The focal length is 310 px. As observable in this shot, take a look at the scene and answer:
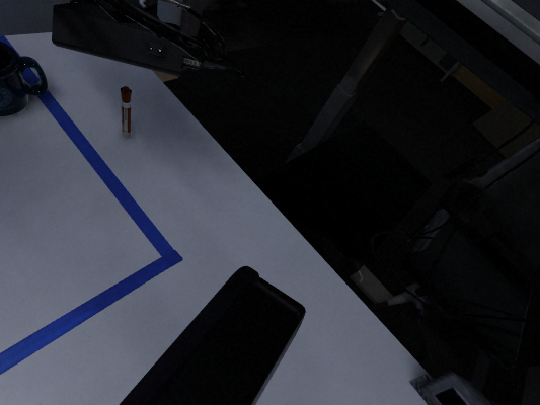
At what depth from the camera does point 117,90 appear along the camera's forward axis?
2.318 ft

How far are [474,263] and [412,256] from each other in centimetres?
30.4

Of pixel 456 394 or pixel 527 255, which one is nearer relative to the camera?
pixel 456 394

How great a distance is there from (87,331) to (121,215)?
0.19 metres

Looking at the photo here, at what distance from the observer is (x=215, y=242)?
58.5 cm

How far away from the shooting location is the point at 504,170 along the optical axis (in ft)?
3.53

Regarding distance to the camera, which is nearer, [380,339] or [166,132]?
[380,339]

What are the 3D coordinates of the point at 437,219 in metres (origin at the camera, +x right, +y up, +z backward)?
(0.694, -0.070, -1.244)

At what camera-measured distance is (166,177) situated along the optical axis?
24.66 inches

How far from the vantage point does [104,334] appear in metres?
0.45

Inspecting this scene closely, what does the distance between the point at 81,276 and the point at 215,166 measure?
32.9 cm

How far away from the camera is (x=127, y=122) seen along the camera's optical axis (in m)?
0.61

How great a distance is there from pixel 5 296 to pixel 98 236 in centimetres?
13.6

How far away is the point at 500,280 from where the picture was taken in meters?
1.17

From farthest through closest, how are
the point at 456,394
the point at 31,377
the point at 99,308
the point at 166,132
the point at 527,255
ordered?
the point at 527,255 > the point at 166,132 > the point at 456,394 > the point at 99,308 > the point at 31,377

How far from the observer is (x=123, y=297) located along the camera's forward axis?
0.48 meters

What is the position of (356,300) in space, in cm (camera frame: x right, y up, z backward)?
(17.8, -20.2, -62.5)
